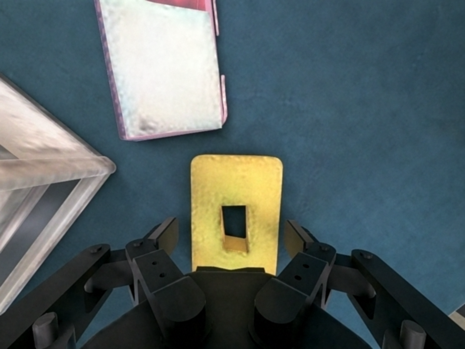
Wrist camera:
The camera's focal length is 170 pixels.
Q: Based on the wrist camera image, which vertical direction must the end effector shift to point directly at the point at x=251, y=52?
up
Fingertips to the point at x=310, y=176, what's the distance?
3.3 in
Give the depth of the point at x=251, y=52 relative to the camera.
5.7 in
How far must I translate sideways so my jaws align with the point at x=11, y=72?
7.2 in to the left
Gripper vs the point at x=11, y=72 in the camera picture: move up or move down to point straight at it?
up
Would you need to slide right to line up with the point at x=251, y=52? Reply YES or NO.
YES
